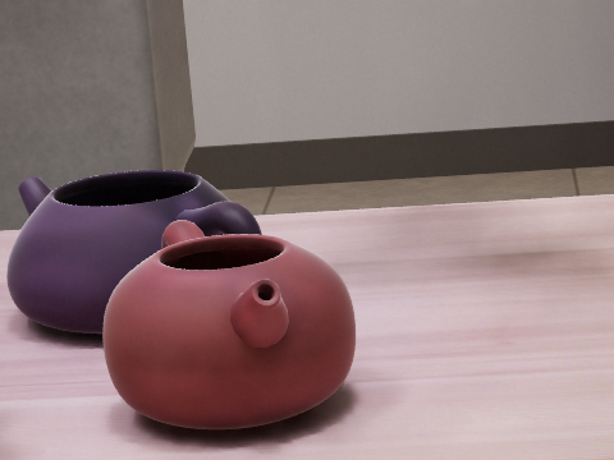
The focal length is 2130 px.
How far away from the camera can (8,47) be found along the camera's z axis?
3.713 ft

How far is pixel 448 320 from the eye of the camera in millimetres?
771

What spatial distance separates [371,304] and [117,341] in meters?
0.154

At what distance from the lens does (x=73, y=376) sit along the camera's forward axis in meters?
0.742

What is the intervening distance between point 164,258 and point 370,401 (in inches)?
3.20

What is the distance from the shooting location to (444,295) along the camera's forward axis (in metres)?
0.801

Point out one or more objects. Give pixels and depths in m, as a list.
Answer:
- red teapot (227,313): 0.652 m

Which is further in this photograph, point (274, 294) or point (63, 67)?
point (63, 67)

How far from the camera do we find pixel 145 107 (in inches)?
44.73

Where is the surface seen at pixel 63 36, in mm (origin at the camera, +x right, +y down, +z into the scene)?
(-129, -103, 1128)

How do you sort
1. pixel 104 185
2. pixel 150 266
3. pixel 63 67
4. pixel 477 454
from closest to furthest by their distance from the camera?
pixel 477 454, pixel 150 266, pixel 104 185, pixel 63 67

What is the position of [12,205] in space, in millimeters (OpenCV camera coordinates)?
(-160, -14, 1153)

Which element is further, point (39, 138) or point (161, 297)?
point (39, 138)

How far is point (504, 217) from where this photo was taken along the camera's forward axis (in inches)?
35.75

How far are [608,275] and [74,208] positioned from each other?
20.3 centimetres

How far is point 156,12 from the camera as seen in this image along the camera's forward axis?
1162 mm

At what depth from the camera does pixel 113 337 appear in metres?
0.672

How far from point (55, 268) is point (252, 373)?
14.5 centimetres
